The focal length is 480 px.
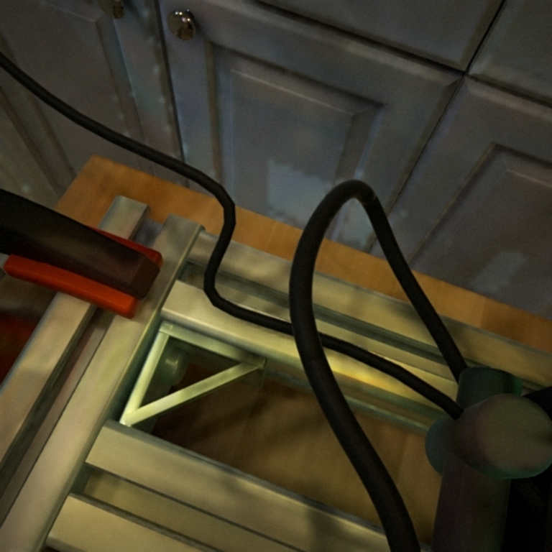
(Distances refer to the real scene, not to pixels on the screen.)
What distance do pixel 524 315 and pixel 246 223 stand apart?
0.447 feet

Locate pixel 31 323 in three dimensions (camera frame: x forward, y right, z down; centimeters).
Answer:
(20.1, -10.3, 2.0)

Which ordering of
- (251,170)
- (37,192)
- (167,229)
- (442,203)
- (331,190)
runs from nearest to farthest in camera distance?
(331,190)
(167,229)
(442,203)
(251,170)
(37,192)

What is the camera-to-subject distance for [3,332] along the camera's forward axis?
0.653ft

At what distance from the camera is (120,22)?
0.529 metres

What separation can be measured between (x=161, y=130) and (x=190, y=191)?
1.592ft

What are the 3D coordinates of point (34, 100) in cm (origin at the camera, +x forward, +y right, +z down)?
(75.2, -38.2, -27.8)

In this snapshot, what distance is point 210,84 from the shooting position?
1.844 feet

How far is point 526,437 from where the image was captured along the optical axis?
123 millimetres

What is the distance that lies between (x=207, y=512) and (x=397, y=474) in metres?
0.082

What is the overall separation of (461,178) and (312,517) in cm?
46.6

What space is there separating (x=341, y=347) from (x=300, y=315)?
0.049 metres

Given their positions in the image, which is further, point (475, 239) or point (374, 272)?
point (475, 239)

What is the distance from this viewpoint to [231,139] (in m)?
0.635

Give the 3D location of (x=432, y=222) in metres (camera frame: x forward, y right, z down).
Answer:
(0.611, 0.201, -0.069)

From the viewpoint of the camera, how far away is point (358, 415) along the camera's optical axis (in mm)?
195

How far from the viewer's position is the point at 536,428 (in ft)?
0.406

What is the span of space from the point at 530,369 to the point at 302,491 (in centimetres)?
9.5

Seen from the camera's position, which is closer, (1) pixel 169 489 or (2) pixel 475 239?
(1) pixel 169 489

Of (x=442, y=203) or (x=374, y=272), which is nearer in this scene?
(x=374, y=272)

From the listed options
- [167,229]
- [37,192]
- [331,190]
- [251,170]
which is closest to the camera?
[331,190]

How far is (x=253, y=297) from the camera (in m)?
0.184

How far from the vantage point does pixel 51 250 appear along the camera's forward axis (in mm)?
150
